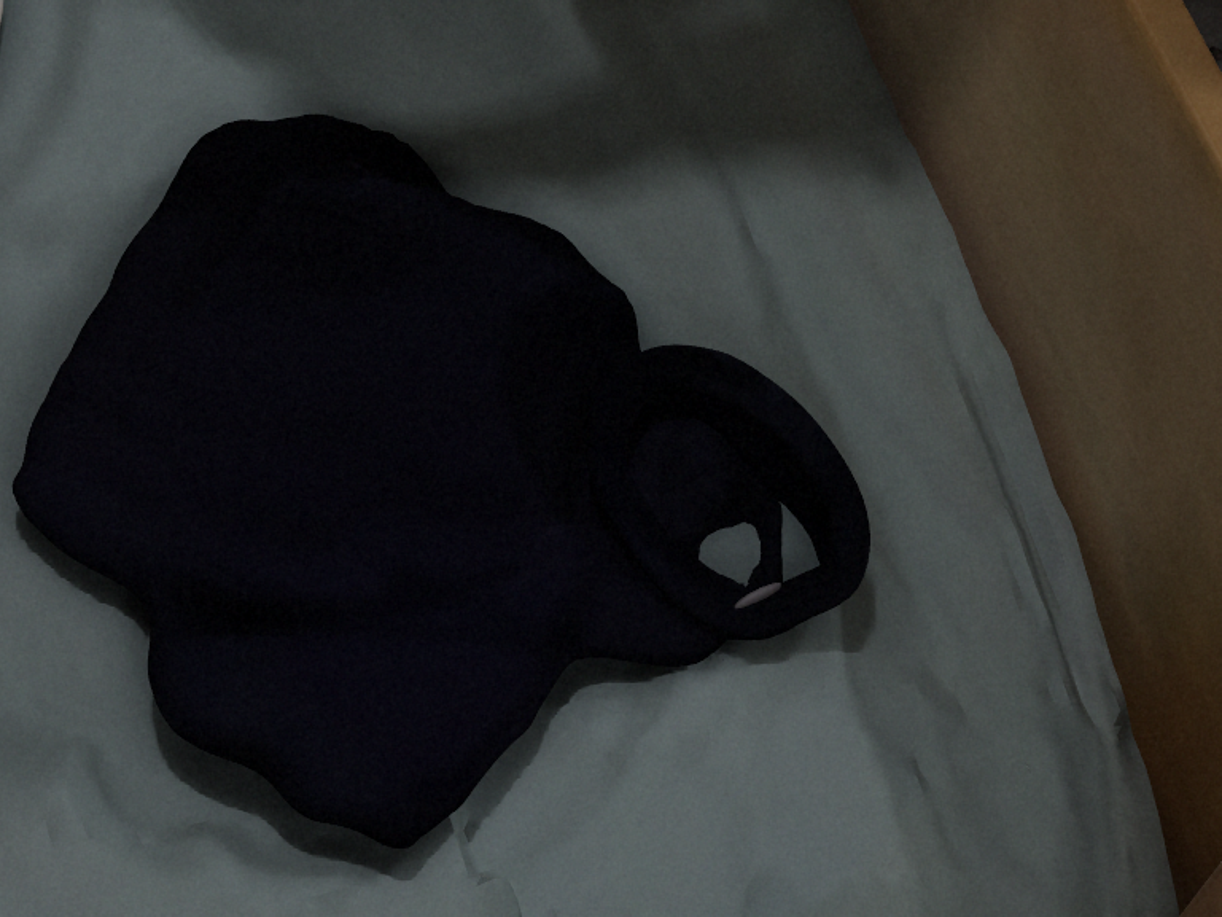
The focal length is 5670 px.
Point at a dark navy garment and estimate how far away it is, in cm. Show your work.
Pixel: (401, 430)
Endpoints: (95, 307), (647, 663)
Size in the image = √((647 − 95)² + (663 − 307)²) = 657 px
Actual size ≈ 20.5 cm
Depth = focal length × actual size ÷ size in the image = 5670 × 20.5 ÷ 657 = 176.9 cm
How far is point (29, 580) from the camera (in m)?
1.76
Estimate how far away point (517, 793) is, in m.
1.77
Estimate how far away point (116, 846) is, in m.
1.72
